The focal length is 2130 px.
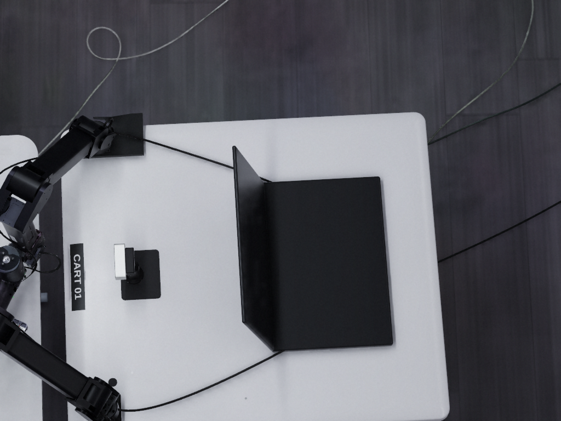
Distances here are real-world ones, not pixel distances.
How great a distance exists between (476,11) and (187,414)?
1632 millimetres

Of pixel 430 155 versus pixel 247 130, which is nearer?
pixel 247 130

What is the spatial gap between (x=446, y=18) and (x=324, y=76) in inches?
14.26

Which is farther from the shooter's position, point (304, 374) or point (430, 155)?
point (430, 155)

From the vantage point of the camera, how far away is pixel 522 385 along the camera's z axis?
530.1 centimetres

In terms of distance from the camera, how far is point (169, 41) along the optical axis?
557.1 centimetres

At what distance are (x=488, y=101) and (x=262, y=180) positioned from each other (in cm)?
107.7

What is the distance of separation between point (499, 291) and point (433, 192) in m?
0.307

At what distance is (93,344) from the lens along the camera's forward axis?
4546 mm

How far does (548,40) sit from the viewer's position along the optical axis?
18.350 ft

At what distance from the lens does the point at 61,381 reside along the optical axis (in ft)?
14.201

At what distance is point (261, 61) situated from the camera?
5563 mm

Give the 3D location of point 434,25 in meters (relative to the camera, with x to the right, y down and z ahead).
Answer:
(0.405, -0.486, 5.602)

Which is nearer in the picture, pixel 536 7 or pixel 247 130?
pixel 247 130

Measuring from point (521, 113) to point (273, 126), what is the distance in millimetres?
1040

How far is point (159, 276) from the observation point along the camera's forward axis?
4592 mm

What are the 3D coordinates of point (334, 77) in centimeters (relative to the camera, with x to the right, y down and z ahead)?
(14.1, -34.7, 555.2)

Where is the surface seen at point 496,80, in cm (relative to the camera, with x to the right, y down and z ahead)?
(56.3, -33.9, 555.0)

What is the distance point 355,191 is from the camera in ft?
15.225

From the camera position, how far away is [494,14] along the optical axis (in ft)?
18.418

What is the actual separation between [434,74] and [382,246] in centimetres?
106.4
